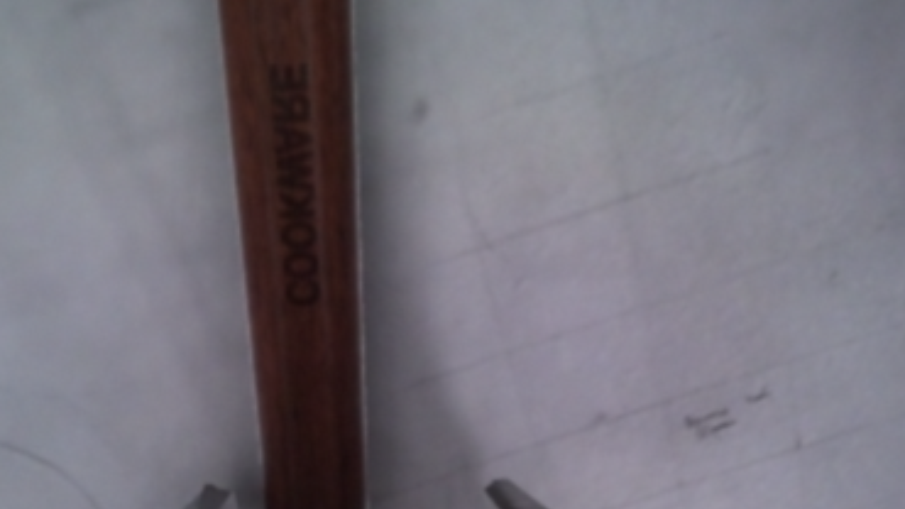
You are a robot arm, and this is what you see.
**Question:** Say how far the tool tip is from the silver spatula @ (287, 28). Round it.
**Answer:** ~7 cm

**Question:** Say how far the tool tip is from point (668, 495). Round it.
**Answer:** ~7 cm

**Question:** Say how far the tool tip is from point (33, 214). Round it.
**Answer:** ~7 cm

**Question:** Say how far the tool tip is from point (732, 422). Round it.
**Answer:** ~7 cm

